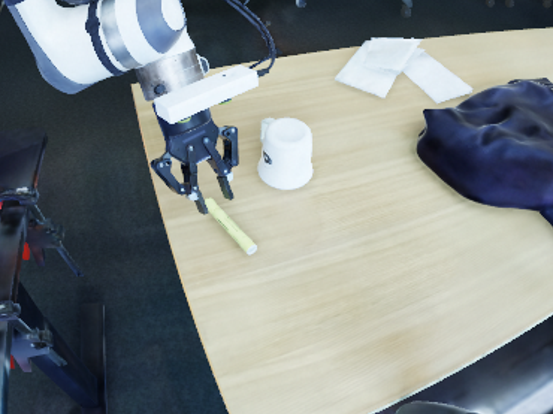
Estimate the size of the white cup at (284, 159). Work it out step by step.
True size ≈ 11.8 cm
Endpoints: (284, 118), (284, 189)
Apparent size = 189 − 118 = 71 px
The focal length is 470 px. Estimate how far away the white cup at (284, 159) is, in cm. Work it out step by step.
Distance = focal length × true size ÷ apparent size = 470 × 11.8 ÷ 71 = 78.1 cm
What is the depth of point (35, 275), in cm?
130.4
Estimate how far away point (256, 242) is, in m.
0.698
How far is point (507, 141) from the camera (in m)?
0.843
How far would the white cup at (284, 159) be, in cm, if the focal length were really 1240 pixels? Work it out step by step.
Distance = focal length × true size ÷ apparent size = 1240 × 11.8 ÷ 71 = 206.1 cm
